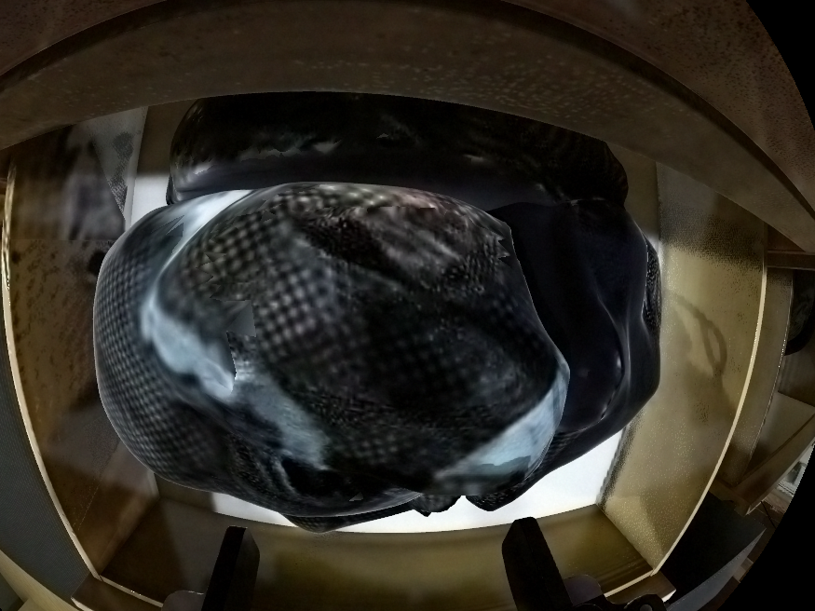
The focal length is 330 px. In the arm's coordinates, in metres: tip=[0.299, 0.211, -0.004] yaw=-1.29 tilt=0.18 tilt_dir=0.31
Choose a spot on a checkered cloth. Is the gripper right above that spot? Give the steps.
Checkered cloth: at (400, 338)
Where the gripper would land: (379, 475)
Offset right in the picture ≈ 0.005 m
Offset up in the picture ≈ 0.064 m
Picture right, in the arm's axes = (cos(yaw), sin(yaw)) = (cos(-1.29), sin(-1.29)) = (0.277, -0.961)
Picture up, in the arm's axes = (-sin(yaw), cos(yaw)) = (0.961, 0.277)
Move = offset right × picture right + offset up × picture up = 0.005 × (0.277, -0.961) + 0.064 × (0.961, 0.277) = (0.063, 0.013) m
New position = tip + move = (0.299, 0.211) + (0.063, 0.013) = (0.362, 0.224) m
Length of the move = √(0.063² + 0.013²) = 0.064 m
Lined up (within 0.02 m)? 0.064 ≥ 0.02, so no
